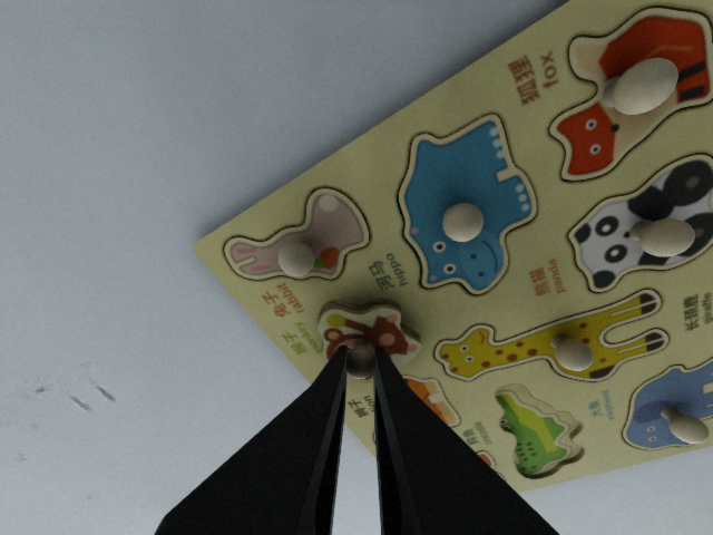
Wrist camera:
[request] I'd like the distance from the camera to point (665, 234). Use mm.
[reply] It's roughly 86 millimeters from the lens.
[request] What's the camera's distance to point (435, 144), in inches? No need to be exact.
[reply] Approximately 3 inches.
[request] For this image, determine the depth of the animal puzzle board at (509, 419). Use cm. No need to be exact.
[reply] Roughly 15 centimeters from the viewpoint.
